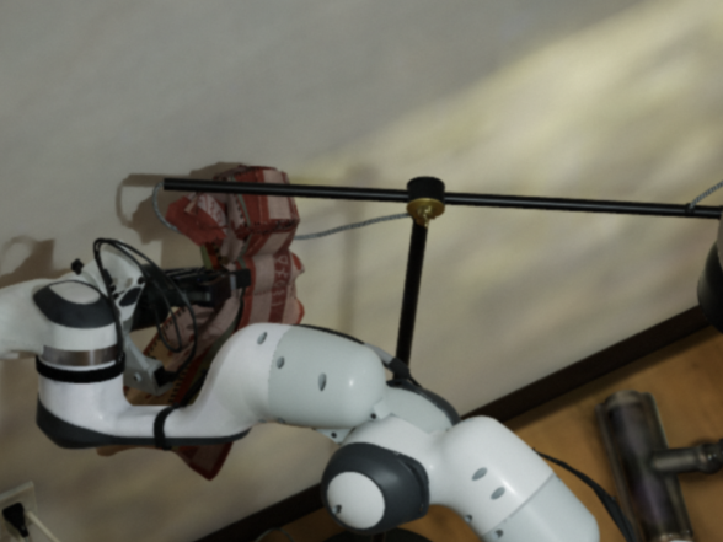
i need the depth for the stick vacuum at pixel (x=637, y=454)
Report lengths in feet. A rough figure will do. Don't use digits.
eighteen feet
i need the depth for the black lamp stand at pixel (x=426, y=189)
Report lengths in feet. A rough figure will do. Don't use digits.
fourteen feet
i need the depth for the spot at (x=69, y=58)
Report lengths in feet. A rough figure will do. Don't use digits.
fourteen feet
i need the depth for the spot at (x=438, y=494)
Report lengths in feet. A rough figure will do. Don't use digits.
thirteen feet
